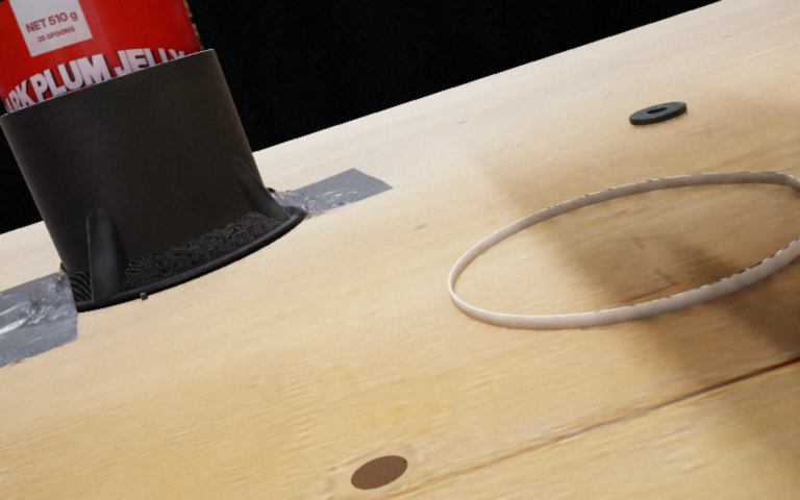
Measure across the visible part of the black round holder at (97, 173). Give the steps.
True size ≈ 6.9 cm
Edges: (103, 81), (196, 278)
Size in pixels = √((196 - 103)² + (278 - 81)²) = 218 px
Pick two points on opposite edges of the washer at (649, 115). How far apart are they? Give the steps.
True size ≈ 1.9 cm
Edges: (629, 120), (686, 106)
Size in pixels = √((686 - 629)² + (120 - 106)²) = 59 px
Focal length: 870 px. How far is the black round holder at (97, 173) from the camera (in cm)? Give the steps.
Depth = focal length × true size / size in pixels = 870 × 6.9 / 218 = 27.5 cm
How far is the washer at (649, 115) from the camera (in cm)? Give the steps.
Depth = focal length × true size / size in pixels = 870 × 1.9 / 59 = 28.0 cm
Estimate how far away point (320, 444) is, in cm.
14.5
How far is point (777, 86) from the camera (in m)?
0.289
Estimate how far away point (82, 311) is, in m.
0.285
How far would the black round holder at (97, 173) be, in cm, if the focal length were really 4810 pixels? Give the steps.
Depth = focal length × true size / size in pixels = 4810 × 6.9 / 218 = 152.2 cm
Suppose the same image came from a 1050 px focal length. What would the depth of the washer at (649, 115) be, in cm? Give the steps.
Depth = focal length × true size / size in pixels = 1050 × 1.9 / 59 = 33.8 cm
